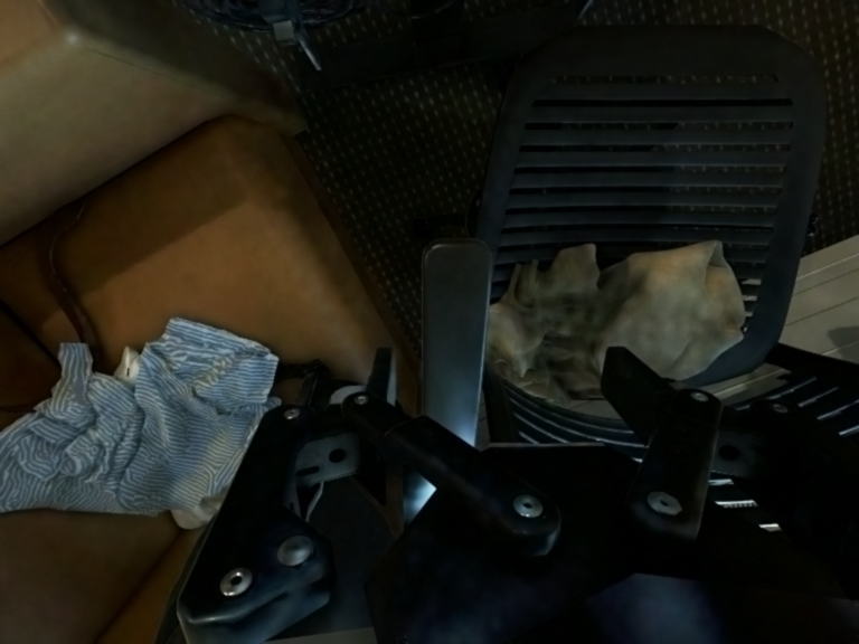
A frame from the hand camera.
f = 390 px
What's the left-right separation from the fingertips to the surface at [5, 37]?
=> The side offset from the fingertips to the surface at [5, 37] works out to 0.321 m left.
Using the camera on my hand, how far up or down is the surface at [5, 37] from where I point?
=> In the tool frame, the up-or-down offset from the tool line to the surface at [5, 37] is 0.163 m up.
I need the distance from the fingertips to the surface at [361, 517].
=> The gap between the jaw tips and the surface at [361, 517] is about 0.352 m.
Find the depth of the surface at [470, 320].
=> In camera coordinates, the surface at [470, 320] has a depth of 0.303 m.
What forward advance puts the fingertips level with the surface at [5, 37]?
=> Along the gripper's pointing direction, the surface at [5, 37] lies ahead of the fingertips by 0.177 m.
